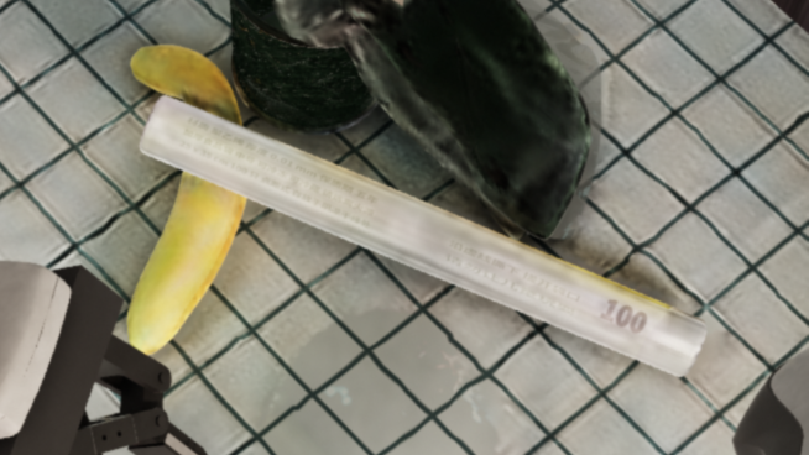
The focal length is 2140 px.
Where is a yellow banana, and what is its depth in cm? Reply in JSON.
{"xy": [152, 324], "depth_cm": 107.4}
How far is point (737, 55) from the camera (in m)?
1.209
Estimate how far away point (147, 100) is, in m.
1.161
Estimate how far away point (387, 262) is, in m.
1.131
